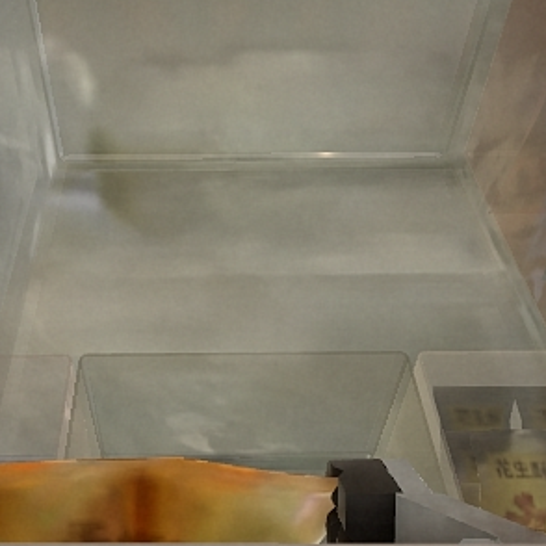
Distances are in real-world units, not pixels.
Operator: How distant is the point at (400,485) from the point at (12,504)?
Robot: About 7.0 centimetres.
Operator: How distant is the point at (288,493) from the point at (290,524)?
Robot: About 0.9 centimetres.
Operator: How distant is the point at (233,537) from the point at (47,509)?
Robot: About 3.5 centimetres.
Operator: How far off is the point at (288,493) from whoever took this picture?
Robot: About 12.8 centimetres.
